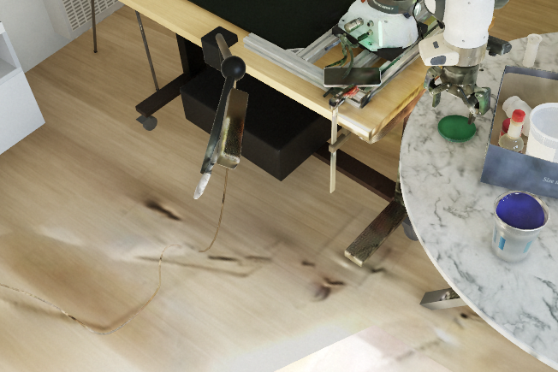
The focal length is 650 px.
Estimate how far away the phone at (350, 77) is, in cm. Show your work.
True span ≈ 14.6 cm
Edges: (323, 77), (380, 77)
Apparent span = 380 - 323 = 57 px
Distance = focal length * true span / apparent span = 650 * 14.6 / 57 = 166.5 cm
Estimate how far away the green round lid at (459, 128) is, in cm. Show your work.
True span ≈ 8.8 cm
Edges: (437, 128), (475, 128)
Apparent span = 475 - 437 = 38 px
Distance = focal length * true span / apparent span = 650 * 8.8 / 38 = 150.5 cm
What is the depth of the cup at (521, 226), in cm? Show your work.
True span ≈ 9.0 cm
Edges: (494, 225), (543, 227)
Apparent span = sqrt((543 - 494)^2 + (227 - 225)^2) = 49 px
Distance = focal length * true span / apparent span = 650 * 9.0 / 49 = 119.4 cm
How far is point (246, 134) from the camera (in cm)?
224.0
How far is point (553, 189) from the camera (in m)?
1.35
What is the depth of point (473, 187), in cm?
141.1
